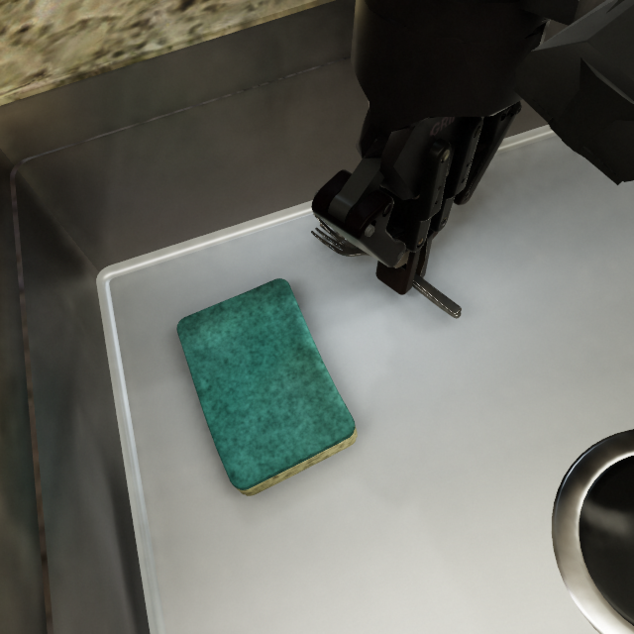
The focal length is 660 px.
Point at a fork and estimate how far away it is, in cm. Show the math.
Location: (448, 306)
Opposite edges: (414, 278), (459, 313)
Span in pixels = sqrt((459 - 414)**2 + (313 - 278)**2) = 57 px
True span ~ 3.1 cm
Depth = focal length * true span / span in pixels = 660 * 3.1 / 57 = 35.9 cm
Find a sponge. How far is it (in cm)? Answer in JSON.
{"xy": [261, 406], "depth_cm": 34.9}
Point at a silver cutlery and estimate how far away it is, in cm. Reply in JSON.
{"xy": [350, 252], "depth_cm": 38.0}
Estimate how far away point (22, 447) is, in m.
0.252
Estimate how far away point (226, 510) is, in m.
0.348
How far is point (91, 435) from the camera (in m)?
0.327
